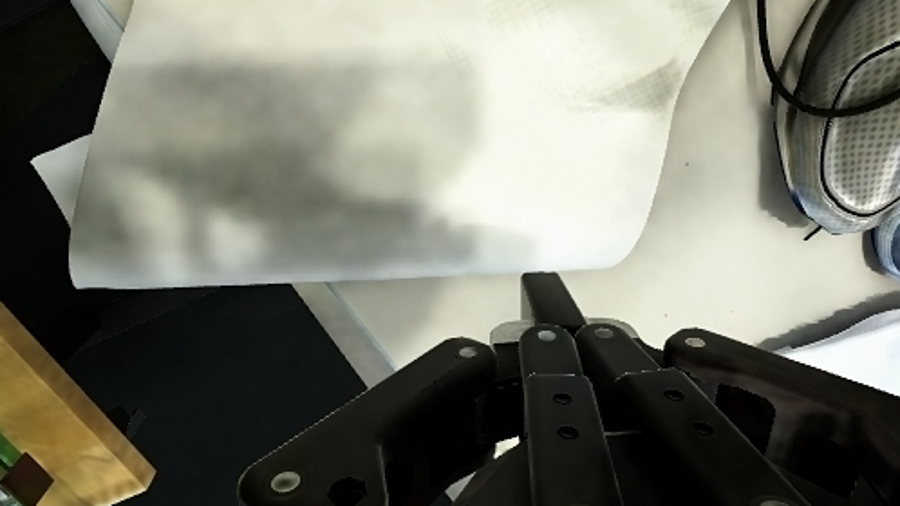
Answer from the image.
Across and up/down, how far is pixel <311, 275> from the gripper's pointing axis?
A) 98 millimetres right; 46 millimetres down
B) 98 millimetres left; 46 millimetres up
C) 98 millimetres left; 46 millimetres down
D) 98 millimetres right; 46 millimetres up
C
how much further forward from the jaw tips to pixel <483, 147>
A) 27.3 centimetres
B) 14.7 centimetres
B
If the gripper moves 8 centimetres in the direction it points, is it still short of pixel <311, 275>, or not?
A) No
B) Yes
B
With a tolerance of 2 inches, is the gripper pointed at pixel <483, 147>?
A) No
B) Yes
B
